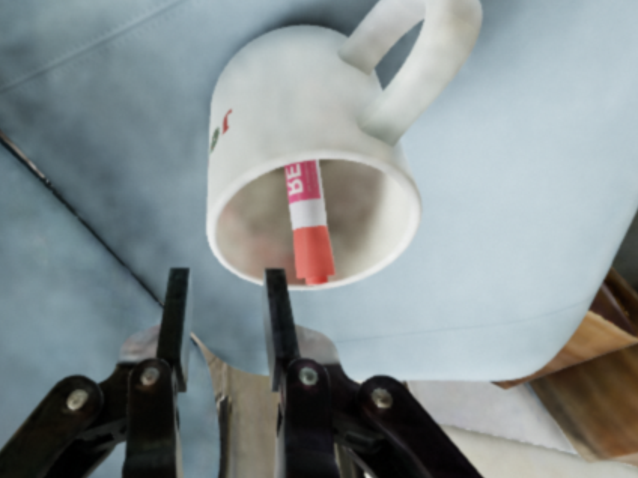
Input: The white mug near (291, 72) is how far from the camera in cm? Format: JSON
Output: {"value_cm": 15.6}
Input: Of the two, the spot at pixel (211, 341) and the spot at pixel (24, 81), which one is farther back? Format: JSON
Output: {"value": "spot at pixel (211, 341)"}
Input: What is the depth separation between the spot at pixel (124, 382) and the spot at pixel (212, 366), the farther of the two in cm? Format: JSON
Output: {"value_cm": 143.0}
